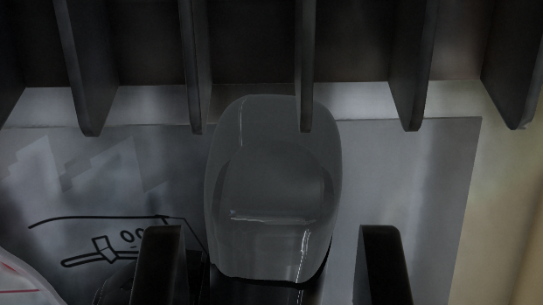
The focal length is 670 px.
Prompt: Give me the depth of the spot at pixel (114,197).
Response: The z-distance from the camera to the spot at pixel (114,197) is 153 millimeters.

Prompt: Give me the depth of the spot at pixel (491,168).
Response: The z-distance from the camera to the spot at pixel (491,168) is 150 millimeters.

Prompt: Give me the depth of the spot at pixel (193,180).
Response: The z-distance from the camera to the spot at pixel (193,180) is 150 millimeters.

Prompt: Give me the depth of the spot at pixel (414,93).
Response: The z-distance from the camera to the spot at pixel (414,93) is 97 millimeters.

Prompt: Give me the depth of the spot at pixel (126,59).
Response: The z-distance from the camera to the spot at pixel (126,59) is 116 millimeters.

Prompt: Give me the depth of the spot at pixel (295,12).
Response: The z-distance from the camera to the spot at pixel (295,12) is 111 millimeters.

